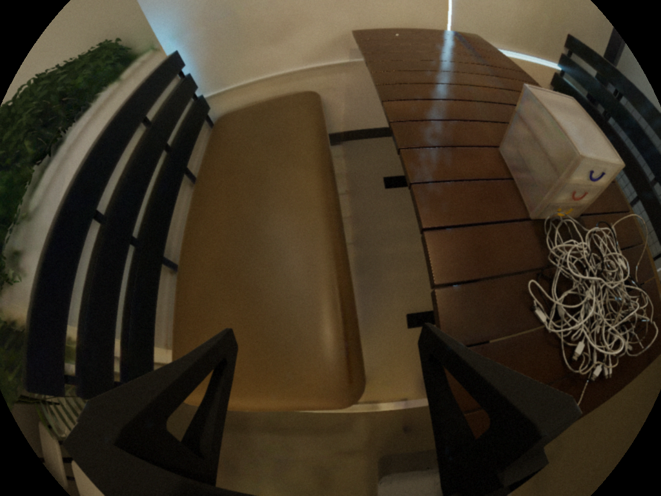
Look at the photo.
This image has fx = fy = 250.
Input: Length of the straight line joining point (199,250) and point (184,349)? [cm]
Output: Around 34.7 centimetres
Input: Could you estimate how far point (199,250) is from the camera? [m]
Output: Around 0.794 metres
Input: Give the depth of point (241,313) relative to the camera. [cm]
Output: Around 67.3 centimetres
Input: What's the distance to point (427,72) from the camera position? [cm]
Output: Around 53.3 centimetres
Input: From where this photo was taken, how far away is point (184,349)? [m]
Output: Around 0.646 metres
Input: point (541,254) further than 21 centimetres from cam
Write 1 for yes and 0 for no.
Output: 1
